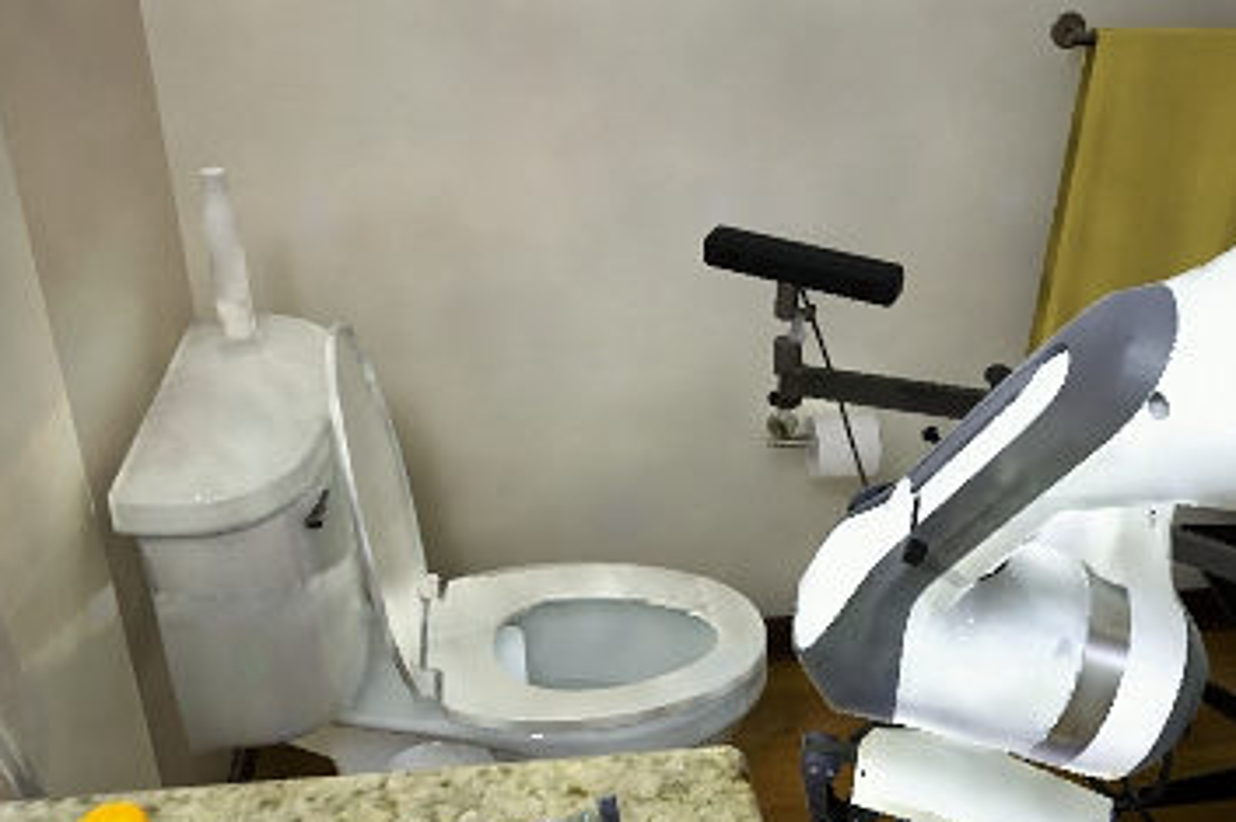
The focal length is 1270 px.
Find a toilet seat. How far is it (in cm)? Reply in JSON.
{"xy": [733, 620], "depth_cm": 170.0}
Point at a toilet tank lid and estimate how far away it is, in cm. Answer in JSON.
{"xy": [215, 397], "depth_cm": 140.9}
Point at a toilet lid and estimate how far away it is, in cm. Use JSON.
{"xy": [393, 589], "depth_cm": 153.9}
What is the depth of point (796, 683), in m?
2.251
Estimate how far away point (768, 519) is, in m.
2.148
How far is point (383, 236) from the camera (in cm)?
180.1
